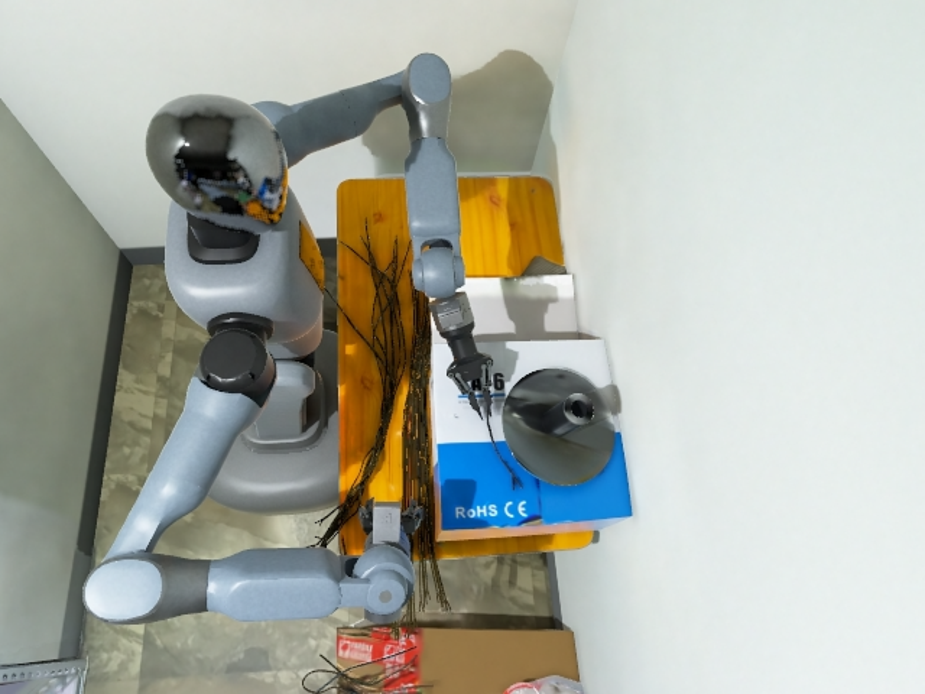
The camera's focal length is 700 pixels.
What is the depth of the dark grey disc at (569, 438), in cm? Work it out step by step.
True size ≈ 23.3 cm
Edge pixels: (515, 384), (601, 469)
Size in pixels = √((601 − 515)² + (469 − 384)²) = 121 px
Distance = focal length × true size ÷ size in pixels = 700 × 23.3 ÷ 121 = 134.8 cm
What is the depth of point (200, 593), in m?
0.96
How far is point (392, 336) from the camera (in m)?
1.69
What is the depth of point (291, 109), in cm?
123.6
